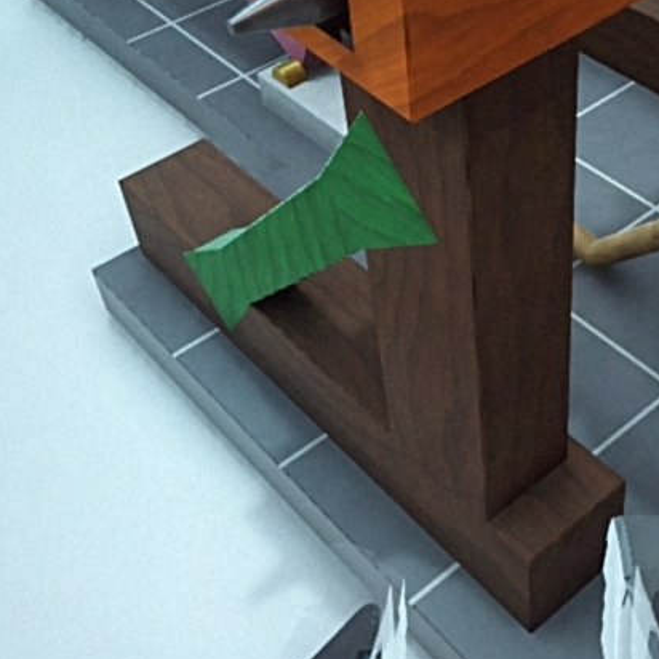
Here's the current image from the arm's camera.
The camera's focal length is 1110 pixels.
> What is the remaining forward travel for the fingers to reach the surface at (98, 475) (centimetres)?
9 centimeters
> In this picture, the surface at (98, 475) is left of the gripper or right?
Left
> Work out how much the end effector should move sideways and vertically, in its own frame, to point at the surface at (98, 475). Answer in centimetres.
Left 7 centimeters and down 4 centimeters
